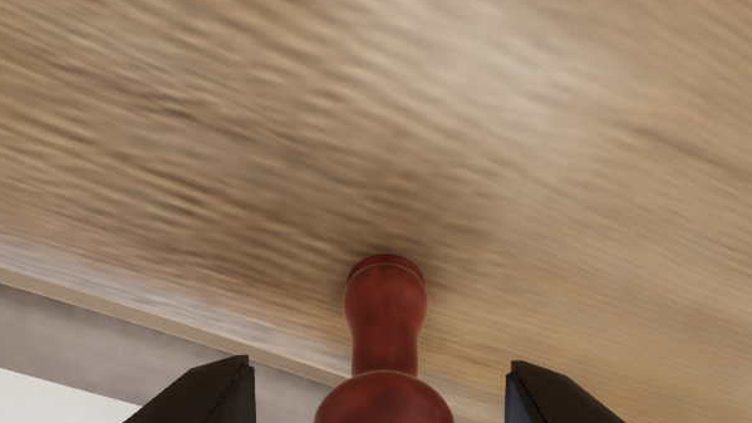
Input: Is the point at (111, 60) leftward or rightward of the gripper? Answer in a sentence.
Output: To grasp the point at (111, 60), the jaws have to slide left.
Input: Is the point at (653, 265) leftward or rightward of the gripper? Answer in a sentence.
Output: To grasp the point at (653, 265), the jaws have to slide right.
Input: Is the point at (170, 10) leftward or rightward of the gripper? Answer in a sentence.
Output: To grasp the point at (170, 10), the jaws have to slide left.
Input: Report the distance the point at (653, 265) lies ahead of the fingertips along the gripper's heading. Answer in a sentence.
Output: The axial distance from the jaws to the point at (653, 265) is 3.7 cm.
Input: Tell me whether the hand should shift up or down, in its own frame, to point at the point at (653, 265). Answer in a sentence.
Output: To aim directly at the point at (653, 265), the end effector must shift, in its own frame, up.
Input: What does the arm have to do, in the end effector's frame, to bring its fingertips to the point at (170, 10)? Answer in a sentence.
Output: The hand-frame displacement from the fingertips to the point at (170, 10) is 4.7 cm to the left, 8.5 cm up and 1.5 cm forward.
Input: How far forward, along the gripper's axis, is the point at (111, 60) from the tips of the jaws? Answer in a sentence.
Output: Projected onto the approach axis, the distance from the fingertips to the point at (111, 60) comes to 1.9 cm.
